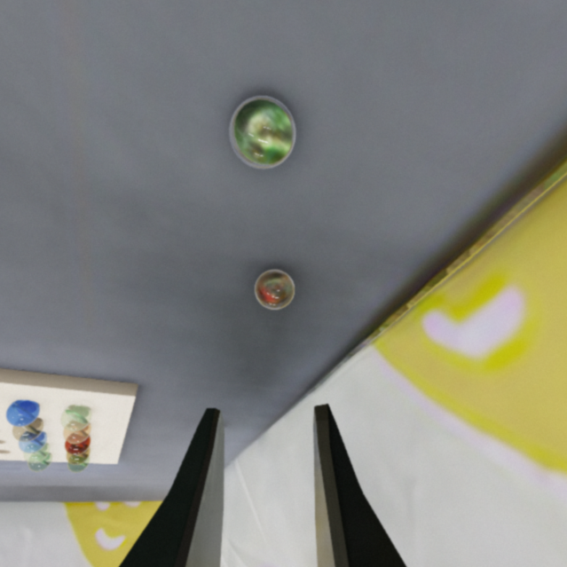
Q: Which is nearer to the camera, would you say: the brown red marble seen at (x=273, y=291) or the green marble seen at (x=267, y=120)? Tell me briefly.
A: The green marble is in front.
Q: Which is nearer to the camera, would you say: the blue marble seen at (x=19, y=408) or point (x=187, y=528)? Tell me briefly.
A: Point (x=187, y=528) is in front.
Q: Which is nearer to the camera, would you say: point (x=324, y=437) or point (x=30, y=337)? Tell me briefly.
A: Point (x=324, y=437) is in front.
Q: Which is nearer to the camera, would you say: point (x=327, y=552) or point (x=68, y=232)? Tell me briefly.
A: Point (x=327, y=552) is in front.
Q: what depth is point (x=534, y=165) at
(in cm) Tell me briefly.
A: Close to 9.4 cm.
Q: Give me the range from the camera to point (x=455, y=129). (in cm) Tell me briefly.
A: Approximately 8.5 cm.
Q: If you stretched a string from the blue marble seen at (x=19, y=408) straight to point (x=324, y=437), how long would it be? (in cm) Tell me briefly.
A: Close to 16.0 cm.
